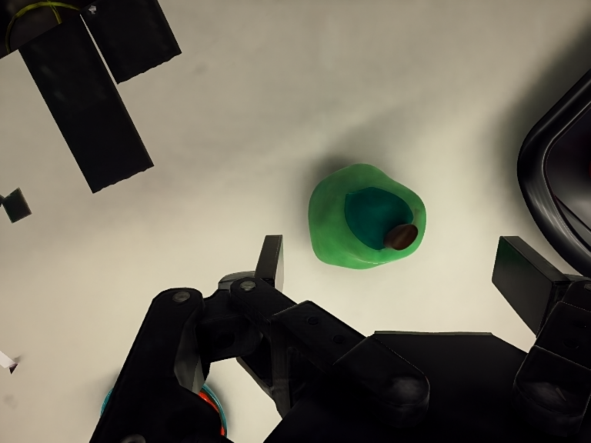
If the end effector travels 2 cm straight along where it's pointed, does it stop short of the green pear near column 352, row 210? (Y/N)
=> Y.
The spot at column 302, row 183 on the left side of the tool? (Y/N)
=> Y.
Fingertips: closer than 30 cm to the spot at column 494, row 307? (Y/N)
=> Y.
The spot at column 388, row 259: how far above or below the gripper axis, as the wrist camera sees it? Use centimeters. Leave out the unit. Count up as positive.
=> -2
Would moving the gripper 20 cm in its pointing direction leave it still before the spot at column 302, row 183? (Y/N)
=> N.
How far does the hand have to reach forward to get level with the spot at column 388, row 259? Use centimeters. Leave out the unit.
=> 2
